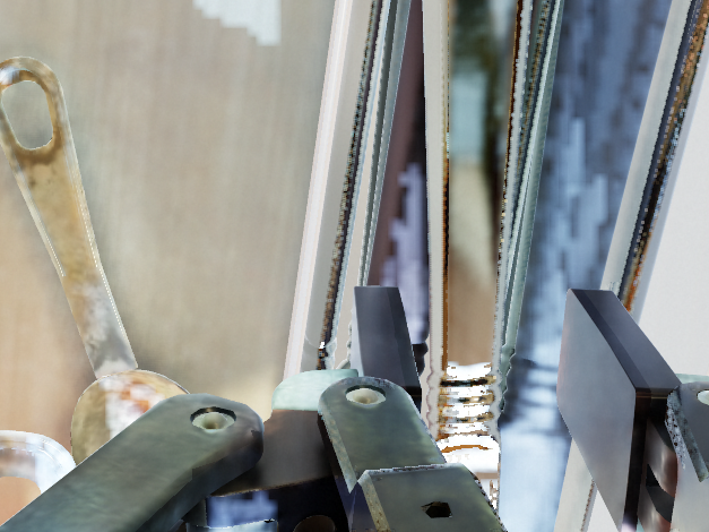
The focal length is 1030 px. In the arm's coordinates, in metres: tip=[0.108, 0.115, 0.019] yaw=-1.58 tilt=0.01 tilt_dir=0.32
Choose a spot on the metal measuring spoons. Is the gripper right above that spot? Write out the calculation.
Metal measuring spoons: at (67, 211)
Spot straight below the gripper: (459, 297)
Error right in the image ≈ -0.076 m
Error up in the image ≈ 0.008 m
Image right, in the arm's axes = (cos(yaw), sin(yaw)) = (cos(-1.58), sin(-1.58)) = (-0.009, -1.000)
Image up, in the arm's axes = (-sin(yaw), cos(yaw)) = (1.000, -0.009)
Move = error right * image right + error up * image up = -0.076 * (-0.009, -1.000) + 0.008 * (1.000, -0.009) = (0.009, 0.076) m
Target = tip + move = (0.108, 0.115) + (0.009, 0.076) = (0.117, 0.191) m
Length of the move = sqrt(0.009^2 + 0.076^2) = 0.077 m
Lined up (within 0.02 m)? 0.077 >= 0.02, so no
